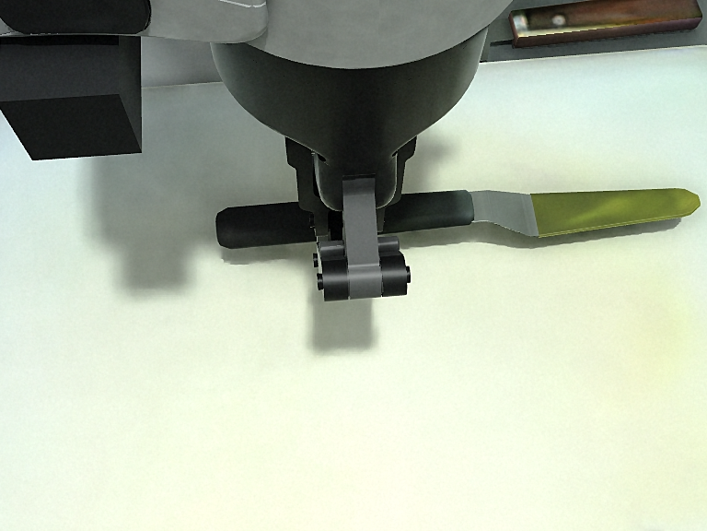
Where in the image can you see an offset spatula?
(435, 212)

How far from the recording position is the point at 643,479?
0.359 metres

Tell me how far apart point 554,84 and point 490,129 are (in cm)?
4.1

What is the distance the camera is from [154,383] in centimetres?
36.5

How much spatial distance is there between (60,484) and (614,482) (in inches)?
8.46

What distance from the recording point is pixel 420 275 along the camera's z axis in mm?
389

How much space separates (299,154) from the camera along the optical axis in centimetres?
27.3

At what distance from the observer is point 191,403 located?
0.363 m

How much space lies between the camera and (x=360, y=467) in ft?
1.168

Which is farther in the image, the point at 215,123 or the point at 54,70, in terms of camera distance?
the point at 215,123

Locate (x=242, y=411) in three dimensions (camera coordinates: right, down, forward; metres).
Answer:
(-0.044, 0.058, 0.362)

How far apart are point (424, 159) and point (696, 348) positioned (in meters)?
0.143

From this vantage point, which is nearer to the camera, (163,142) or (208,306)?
(208,306)

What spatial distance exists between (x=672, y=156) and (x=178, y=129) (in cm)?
22.6

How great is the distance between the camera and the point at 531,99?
426 mm

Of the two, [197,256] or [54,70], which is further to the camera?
[197,256]

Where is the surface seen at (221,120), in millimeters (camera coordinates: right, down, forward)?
(-60, -66, 413)

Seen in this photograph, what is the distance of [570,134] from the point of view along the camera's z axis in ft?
1.377
